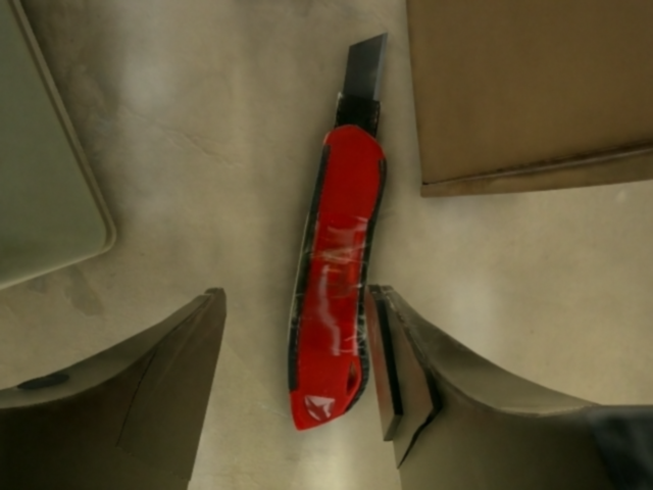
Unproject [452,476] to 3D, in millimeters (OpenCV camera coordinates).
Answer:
(22, 41, 67)

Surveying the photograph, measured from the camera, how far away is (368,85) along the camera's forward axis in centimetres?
18.0

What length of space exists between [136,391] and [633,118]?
10.9 centimetres

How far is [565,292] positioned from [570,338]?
25mm

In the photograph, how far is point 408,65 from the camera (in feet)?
0.609

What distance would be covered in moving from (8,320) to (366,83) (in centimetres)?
21.0

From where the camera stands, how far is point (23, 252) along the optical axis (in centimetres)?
11.9

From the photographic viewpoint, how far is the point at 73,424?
0.203 feet

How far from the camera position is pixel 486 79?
11.5 cm

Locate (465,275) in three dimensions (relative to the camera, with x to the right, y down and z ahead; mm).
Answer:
(72, 16, 197)

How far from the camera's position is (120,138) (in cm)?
18.3

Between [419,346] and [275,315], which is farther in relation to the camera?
[275,315]

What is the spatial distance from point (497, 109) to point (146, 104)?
0.155 m

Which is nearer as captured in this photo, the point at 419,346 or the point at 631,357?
the point at 419,346

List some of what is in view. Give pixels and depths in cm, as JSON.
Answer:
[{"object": "red box cutter knife", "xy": [321, 308], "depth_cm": 17.7}]

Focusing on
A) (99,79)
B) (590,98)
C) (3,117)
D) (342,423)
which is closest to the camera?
(590,98)

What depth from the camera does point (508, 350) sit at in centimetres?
20.3

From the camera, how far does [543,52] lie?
0.290 feet
